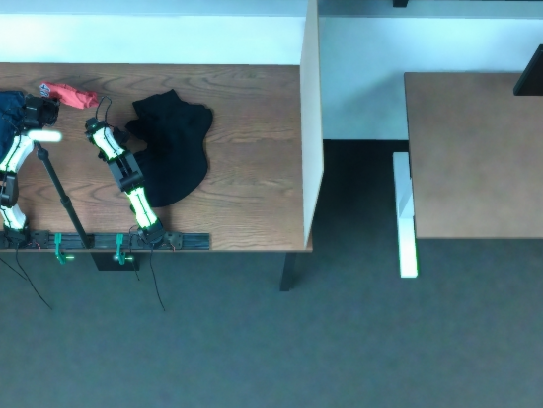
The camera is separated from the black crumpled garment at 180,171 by 3.54 m.
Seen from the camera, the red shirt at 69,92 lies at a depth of 3.40 m.
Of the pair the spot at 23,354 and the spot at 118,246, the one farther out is the spot at 23,354.
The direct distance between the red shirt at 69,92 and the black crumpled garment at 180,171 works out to 0.52 m.
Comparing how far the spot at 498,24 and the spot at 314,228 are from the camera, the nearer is the spot at 498,24.
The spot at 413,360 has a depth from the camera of 4.09 m.
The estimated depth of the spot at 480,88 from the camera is 3.75 m.
